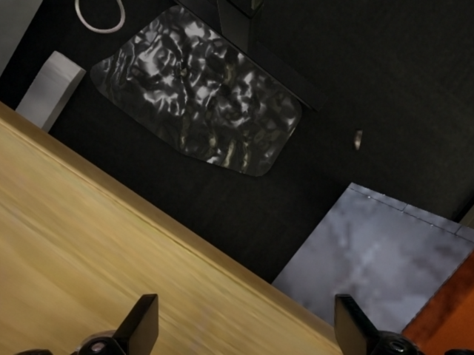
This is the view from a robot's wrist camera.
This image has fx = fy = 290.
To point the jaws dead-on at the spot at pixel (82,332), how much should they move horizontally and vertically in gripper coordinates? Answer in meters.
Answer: 0.113 metres to the left, then 0.046 metres down
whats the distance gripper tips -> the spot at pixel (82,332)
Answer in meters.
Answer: 0.130 metres
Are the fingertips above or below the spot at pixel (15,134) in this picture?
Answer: below
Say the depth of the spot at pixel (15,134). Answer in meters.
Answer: 0.186 metres
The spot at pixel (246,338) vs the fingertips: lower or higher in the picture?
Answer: lower
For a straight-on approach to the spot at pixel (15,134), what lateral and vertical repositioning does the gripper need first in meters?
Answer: 0.146 metres to the left, then 0.090 metres up
